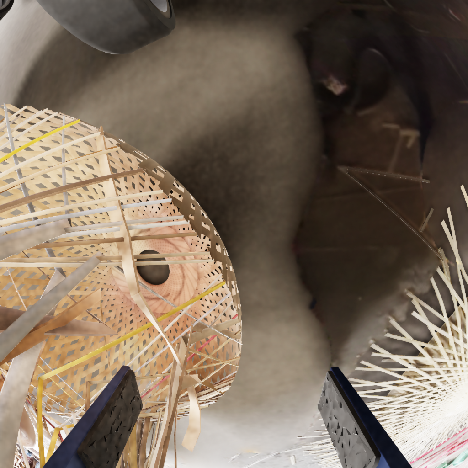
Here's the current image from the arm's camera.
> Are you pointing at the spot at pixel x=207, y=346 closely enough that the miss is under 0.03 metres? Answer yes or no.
No
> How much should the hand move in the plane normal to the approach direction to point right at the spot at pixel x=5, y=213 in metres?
Shift it 0.174 metres left and 0.086 metres up.
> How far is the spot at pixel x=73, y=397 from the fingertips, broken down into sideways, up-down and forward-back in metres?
Move 0.146 metres left, 0.082 metres down and 0.046 metres forward.
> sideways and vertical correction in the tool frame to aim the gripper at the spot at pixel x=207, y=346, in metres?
The alignment correction needed for the spot at pixel x=207, y=346 in the end effector's frame is 0.022 metres left and 0.039 metres down.
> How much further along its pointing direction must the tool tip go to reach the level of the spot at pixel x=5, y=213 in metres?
0.039 metres along the approach axis.
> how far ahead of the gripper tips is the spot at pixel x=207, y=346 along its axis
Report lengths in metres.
Approximately 0.105 metres.
